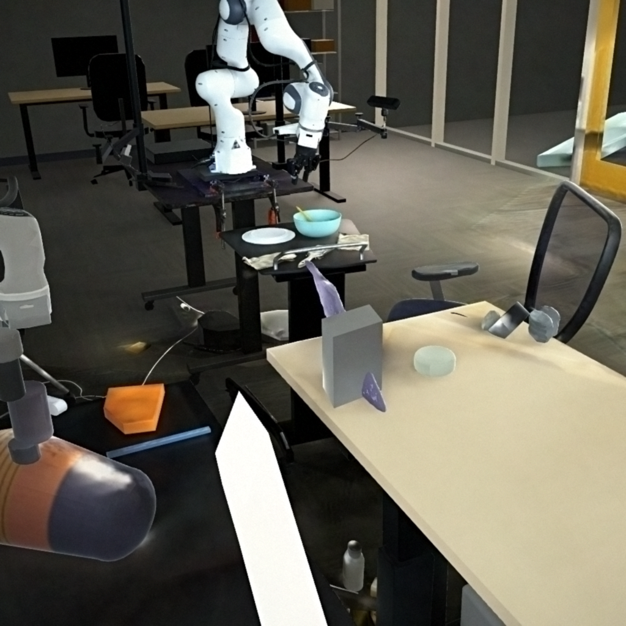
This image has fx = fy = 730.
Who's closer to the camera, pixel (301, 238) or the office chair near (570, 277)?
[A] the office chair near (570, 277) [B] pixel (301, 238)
[A]
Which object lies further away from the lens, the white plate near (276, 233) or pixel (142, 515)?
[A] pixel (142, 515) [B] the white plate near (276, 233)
[B]
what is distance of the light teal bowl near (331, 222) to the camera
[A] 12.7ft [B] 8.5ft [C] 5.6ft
[B]
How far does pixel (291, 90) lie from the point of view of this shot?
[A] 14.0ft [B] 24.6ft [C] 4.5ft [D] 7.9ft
[D]
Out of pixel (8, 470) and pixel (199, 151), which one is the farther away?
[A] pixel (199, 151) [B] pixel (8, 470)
[A]
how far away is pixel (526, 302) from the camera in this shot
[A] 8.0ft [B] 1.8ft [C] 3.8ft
[A]
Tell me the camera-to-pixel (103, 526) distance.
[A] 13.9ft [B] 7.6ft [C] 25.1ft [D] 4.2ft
[D]
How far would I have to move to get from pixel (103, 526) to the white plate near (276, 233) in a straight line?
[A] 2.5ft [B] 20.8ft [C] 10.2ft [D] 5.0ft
[D]
